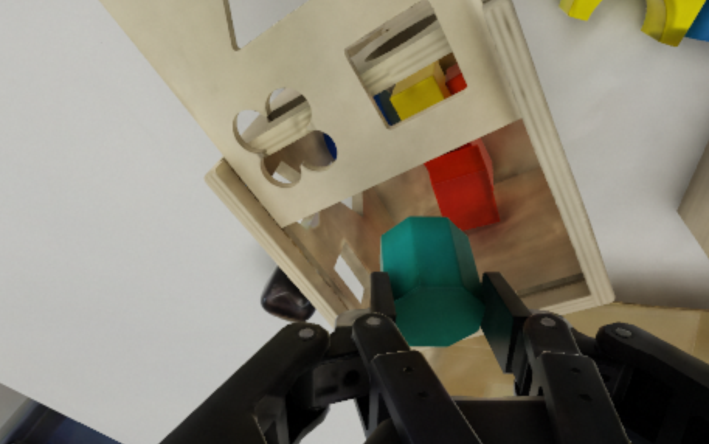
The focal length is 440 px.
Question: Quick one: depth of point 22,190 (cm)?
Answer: around 42.3 cm

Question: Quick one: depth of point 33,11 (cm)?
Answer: around 32.5 cm

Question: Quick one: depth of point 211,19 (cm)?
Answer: around 17.2 cm

